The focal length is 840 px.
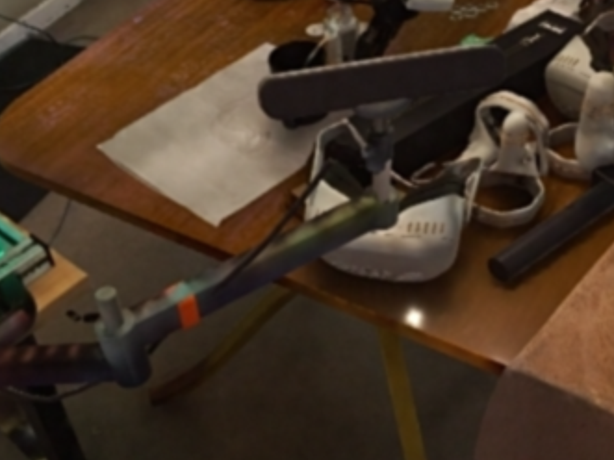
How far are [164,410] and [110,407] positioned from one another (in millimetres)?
124

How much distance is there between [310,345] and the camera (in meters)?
1.925

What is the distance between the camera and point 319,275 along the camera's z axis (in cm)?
99.1

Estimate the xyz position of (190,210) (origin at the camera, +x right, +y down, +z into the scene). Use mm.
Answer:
(-154, -26, 1097)

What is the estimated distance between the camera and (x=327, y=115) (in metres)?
1.218

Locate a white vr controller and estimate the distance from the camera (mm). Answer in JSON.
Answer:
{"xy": [514, 140], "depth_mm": 978}

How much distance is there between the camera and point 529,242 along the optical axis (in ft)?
3.139

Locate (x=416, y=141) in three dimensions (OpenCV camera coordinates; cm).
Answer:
(14.0, -11.4, 107.7)

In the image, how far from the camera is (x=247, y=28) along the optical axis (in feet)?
4.694

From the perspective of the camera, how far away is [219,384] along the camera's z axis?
6.121 ft

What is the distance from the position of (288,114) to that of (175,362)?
1.435 m

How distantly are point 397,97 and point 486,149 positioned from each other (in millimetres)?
517

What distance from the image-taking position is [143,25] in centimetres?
147.8

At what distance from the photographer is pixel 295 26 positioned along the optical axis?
55.85 inches

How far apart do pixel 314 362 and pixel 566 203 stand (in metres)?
0.958
